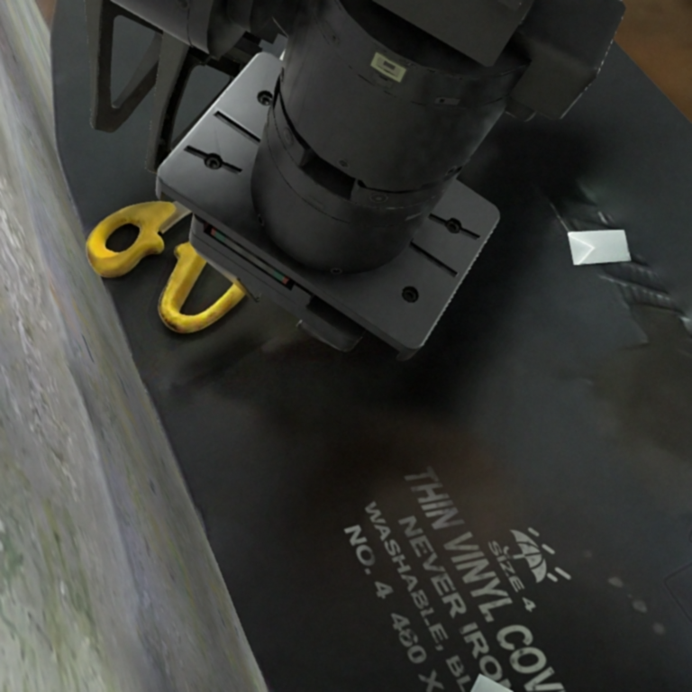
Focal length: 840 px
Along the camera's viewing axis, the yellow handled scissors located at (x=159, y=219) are 469mm out.
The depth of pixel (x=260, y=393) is 410mm.
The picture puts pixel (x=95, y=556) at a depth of 358mm.
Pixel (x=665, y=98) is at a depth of 505mm.
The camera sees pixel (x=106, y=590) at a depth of 355mm.
